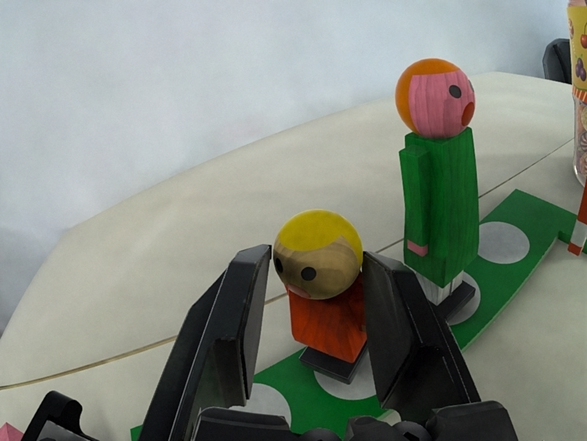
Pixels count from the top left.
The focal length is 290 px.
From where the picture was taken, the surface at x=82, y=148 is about 45 cm away.
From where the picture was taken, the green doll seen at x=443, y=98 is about 8 cm away.
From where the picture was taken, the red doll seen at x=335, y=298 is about 10 cm away.
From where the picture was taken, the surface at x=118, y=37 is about 39 cm away.
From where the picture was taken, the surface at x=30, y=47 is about 32 cm away.
